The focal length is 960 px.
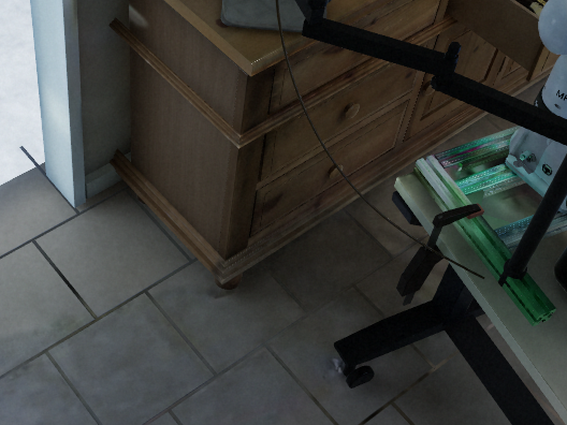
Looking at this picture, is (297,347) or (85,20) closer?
(85,20)

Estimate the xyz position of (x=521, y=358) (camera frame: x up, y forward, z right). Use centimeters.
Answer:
(-25.2, 169.6, 40.6)

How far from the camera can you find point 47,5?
7.085 ft

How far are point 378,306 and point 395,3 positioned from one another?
823 mm

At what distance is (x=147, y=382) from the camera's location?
2.376m

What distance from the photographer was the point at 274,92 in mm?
2095

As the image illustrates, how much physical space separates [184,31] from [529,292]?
0.908m

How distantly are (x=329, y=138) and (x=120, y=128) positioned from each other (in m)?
0.598

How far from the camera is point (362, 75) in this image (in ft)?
7.491

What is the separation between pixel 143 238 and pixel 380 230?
671 millimetres

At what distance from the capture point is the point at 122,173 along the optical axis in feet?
8.757

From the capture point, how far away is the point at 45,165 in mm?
2691

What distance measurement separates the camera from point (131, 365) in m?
2.399

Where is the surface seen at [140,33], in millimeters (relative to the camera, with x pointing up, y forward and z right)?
(421, 2246, -336)

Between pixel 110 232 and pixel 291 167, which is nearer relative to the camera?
pixel 291 167

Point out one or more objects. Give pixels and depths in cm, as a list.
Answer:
- wooden drawer [403,11]: 224.2 cm

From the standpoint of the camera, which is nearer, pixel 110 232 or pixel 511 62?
pixel 110 232

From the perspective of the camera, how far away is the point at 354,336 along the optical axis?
237.3cm
